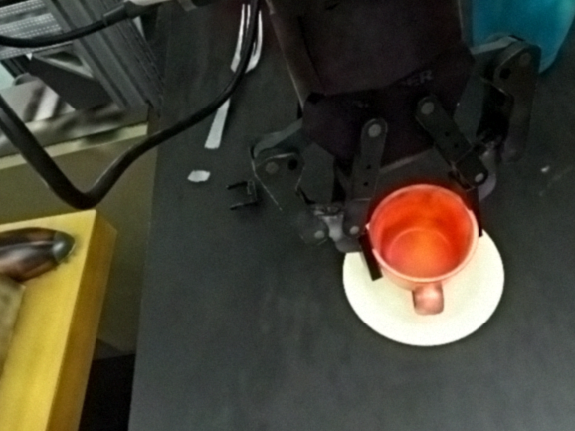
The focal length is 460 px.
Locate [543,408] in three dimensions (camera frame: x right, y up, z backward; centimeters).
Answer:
(13.7, -10.4, -23.6)

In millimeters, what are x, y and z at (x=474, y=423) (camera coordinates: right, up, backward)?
(101, -113, -240)

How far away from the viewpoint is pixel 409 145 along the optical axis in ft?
0.742

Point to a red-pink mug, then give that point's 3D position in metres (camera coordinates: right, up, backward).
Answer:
(410, 220), at (0.080, -0.006, -0.296)

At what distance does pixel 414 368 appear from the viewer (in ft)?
0.862

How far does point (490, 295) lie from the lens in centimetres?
26.7

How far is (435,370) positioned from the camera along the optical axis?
25.9 centimetres

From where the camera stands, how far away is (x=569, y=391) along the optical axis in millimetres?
237

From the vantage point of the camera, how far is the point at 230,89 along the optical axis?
0.721 feet

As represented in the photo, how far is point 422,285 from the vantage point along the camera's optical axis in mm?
244

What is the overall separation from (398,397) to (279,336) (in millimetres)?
82

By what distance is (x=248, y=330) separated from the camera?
0.988ft
